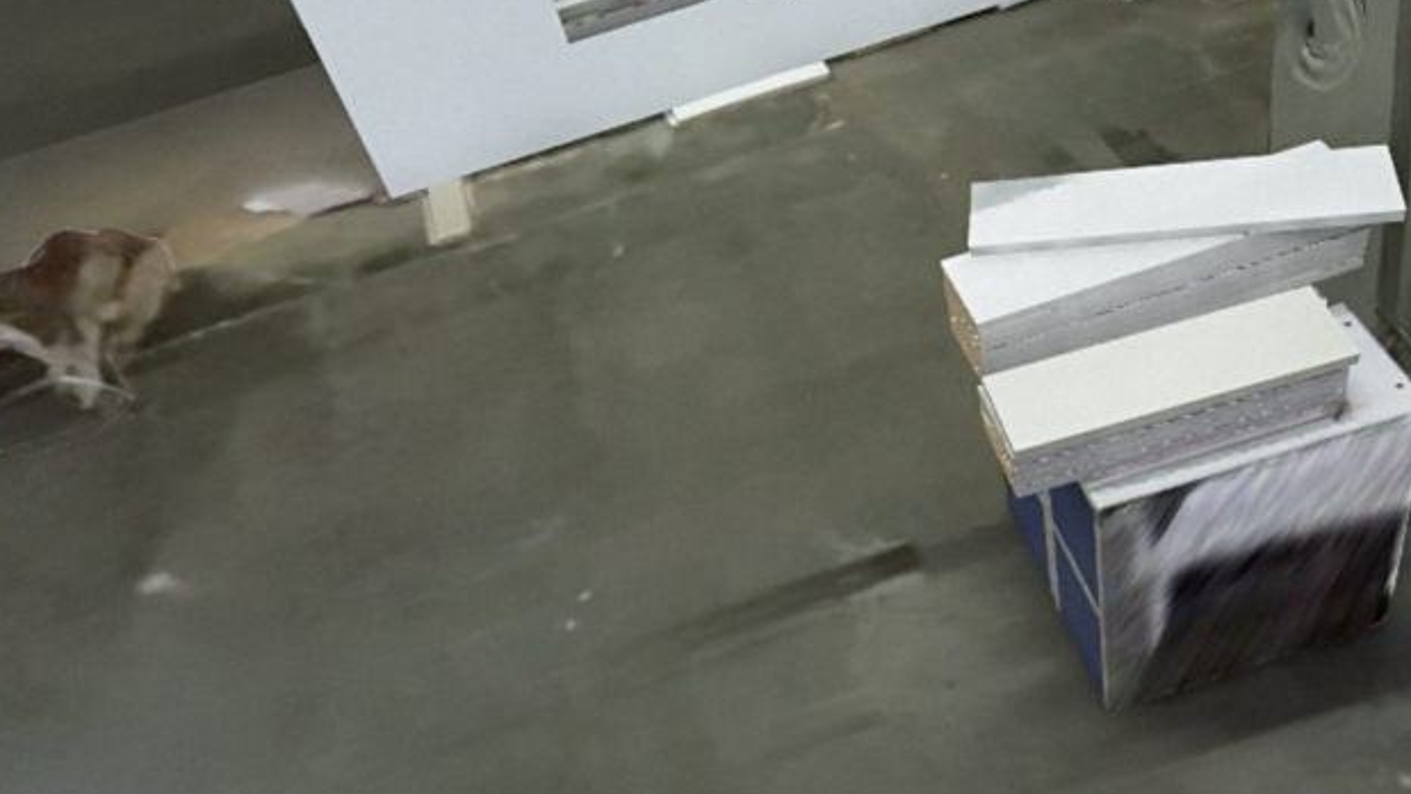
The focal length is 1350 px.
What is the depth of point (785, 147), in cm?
283.4
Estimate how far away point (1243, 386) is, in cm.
148.5
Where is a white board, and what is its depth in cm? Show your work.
Location: (1179, 366)
Edges: (998, 419), (1337, 323)
Apparent span = sqrt((1337 - 998)**2 + (419 - 323)**2) = 352 px
True span ~ 40.2 cm
Distance from the camera = focal length * true span / apparent span = 1350 * 40.2 / 352 = 154.2 cm
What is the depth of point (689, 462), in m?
2.26
